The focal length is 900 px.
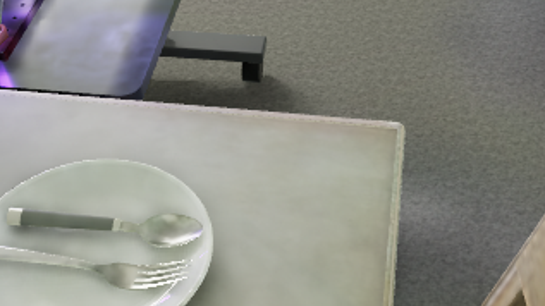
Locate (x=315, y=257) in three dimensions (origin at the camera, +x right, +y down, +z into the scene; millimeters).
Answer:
(34, 84, 729)

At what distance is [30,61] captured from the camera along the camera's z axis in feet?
3.176

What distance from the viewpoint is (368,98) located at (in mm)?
2043

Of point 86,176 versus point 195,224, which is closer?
point 195,224

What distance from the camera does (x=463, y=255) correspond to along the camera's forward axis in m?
1.709

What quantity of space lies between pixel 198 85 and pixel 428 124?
1.746 ft

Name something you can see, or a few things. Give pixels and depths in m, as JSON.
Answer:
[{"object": "black-handled spoon", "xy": [164, 231], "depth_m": 0.732}]

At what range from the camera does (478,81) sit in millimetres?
2079

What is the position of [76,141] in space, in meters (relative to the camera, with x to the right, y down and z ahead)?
(-0.183, -0.010, 0.834)

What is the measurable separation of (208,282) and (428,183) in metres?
1.194

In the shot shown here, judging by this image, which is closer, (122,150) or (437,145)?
(122,150)

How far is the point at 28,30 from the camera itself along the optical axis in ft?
3.315

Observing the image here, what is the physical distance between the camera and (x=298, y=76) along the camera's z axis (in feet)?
6.913

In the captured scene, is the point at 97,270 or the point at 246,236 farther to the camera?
the point at 246,236

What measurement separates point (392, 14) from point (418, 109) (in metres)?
0.366

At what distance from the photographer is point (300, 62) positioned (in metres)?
2.145

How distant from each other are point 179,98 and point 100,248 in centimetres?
135.2

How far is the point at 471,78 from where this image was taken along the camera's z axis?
2.089 meters
